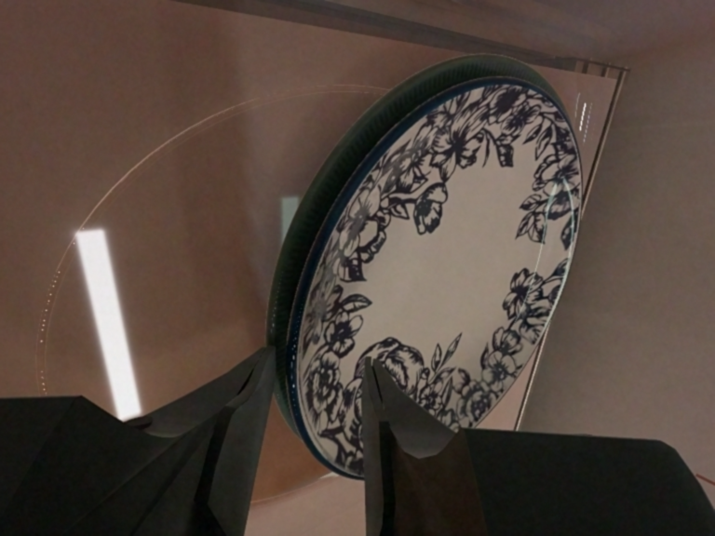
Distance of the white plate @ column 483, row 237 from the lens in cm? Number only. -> 21.6
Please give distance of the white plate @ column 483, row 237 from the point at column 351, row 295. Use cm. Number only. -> 9.3
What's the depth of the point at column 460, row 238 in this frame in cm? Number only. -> 20.3
